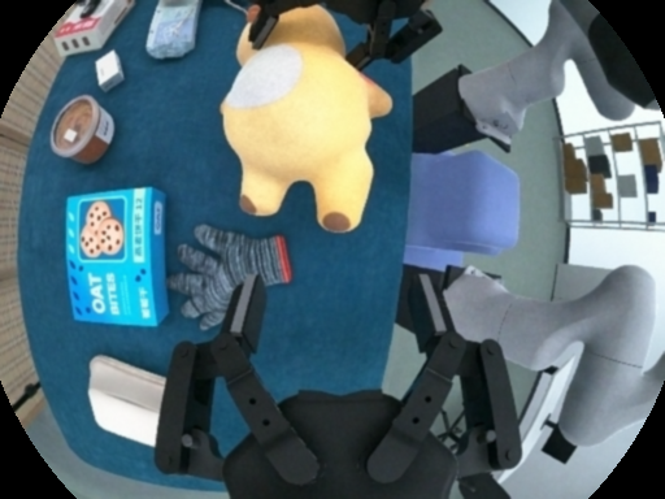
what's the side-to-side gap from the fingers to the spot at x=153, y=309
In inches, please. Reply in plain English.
The left/right displacement of the spot at x=153, y=309 relative to the tool tip is 8.4 inches to the left.
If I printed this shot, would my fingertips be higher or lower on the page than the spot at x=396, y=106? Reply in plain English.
In the shot, the fingertips appear lower than the spot at x=396, y=106.
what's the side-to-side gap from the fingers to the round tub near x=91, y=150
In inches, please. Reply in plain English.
The left/right displacement of the round tub near x=91, y=150 relative to the tool tip is 12.8 inches to the left.
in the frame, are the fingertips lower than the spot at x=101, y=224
Yes.
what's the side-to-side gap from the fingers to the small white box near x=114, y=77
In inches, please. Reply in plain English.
The left/right displacement of the small white box near x=114, y=77 relative to the tool tip is 13.1 inches to the left.
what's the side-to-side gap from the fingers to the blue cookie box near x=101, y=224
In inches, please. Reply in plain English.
The left/right displacement of the blue cookie box near x=101, y=224 relative to the tool tip is 10.8 inches to the left.
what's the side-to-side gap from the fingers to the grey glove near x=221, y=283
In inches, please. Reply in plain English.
The left/right displacement of the grey glove near x=221, y=283 relative to the tool tip is 5.8 inches to the left.
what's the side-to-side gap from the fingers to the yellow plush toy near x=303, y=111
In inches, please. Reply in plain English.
The left/right displacement of the yellow plush toy near x=303, y=111 relative to the tool tip is 0.8 inches to the left.
